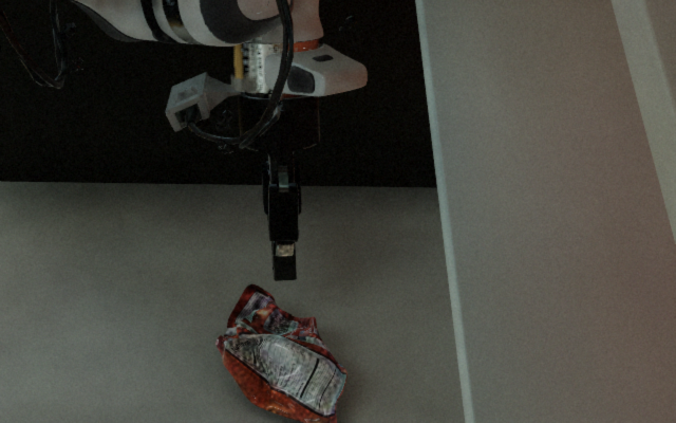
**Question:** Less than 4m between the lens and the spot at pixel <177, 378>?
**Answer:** Yes

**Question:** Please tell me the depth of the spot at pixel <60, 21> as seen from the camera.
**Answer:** Approximately 2.10m

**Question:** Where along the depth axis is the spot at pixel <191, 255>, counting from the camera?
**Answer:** Approximately 2.12m

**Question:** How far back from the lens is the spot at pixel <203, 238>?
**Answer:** Approximately 2.15m

